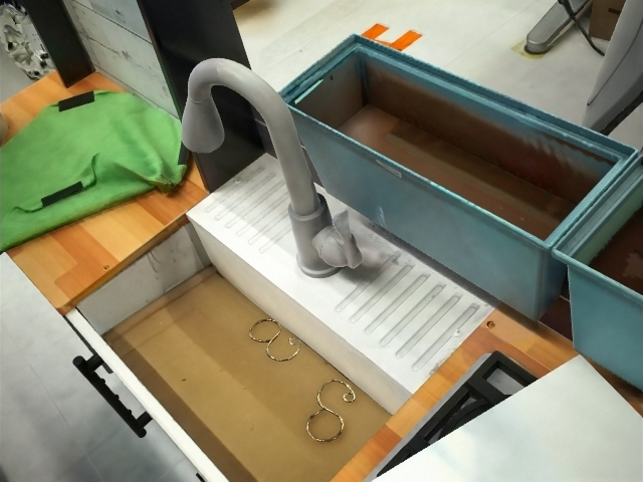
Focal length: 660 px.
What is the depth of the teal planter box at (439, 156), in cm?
54.2
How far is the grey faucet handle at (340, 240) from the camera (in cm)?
56.3
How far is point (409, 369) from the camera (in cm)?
54.9
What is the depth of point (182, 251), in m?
0.741
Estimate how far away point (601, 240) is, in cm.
42.4
